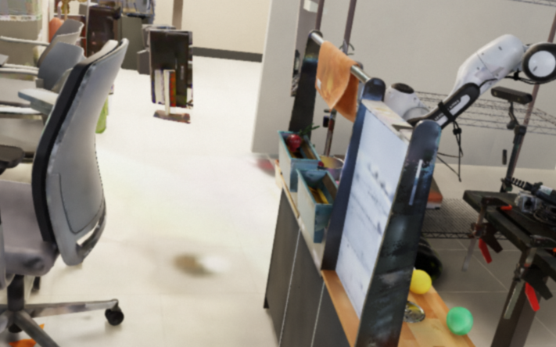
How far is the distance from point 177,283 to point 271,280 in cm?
43.5

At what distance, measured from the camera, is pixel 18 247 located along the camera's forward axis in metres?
1.73

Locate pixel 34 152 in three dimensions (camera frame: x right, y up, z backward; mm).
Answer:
(-924, 80, -2401)

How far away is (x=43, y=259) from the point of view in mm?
1718

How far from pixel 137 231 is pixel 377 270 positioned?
73.18 inches

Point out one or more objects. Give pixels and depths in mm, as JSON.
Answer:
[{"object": "orange towel", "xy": [334, 65], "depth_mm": 1771}, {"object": "office chair", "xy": [5, 226], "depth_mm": 1829}]

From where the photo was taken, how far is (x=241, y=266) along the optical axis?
2.76 metres

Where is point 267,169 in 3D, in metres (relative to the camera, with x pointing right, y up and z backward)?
(-0.063, 0.021, -3.917)

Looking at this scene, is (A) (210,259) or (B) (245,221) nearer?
(A) (210,259)

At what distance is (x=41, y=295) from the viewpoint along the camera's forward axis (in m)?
2.34

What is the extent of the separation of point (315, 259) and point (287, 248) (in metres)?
0.41

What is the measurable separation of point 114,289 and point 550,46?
1757 mm

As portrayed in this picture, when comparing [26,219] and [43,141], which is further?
[26,219]

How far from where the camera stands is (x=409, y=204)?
4.017 ft

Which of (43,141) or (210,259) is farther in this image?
(210,259)

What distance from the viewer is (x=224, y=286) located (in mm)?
2582

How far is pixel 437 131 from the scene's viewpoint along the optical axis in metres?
1.18

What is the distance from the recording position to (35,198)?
5.443 feet
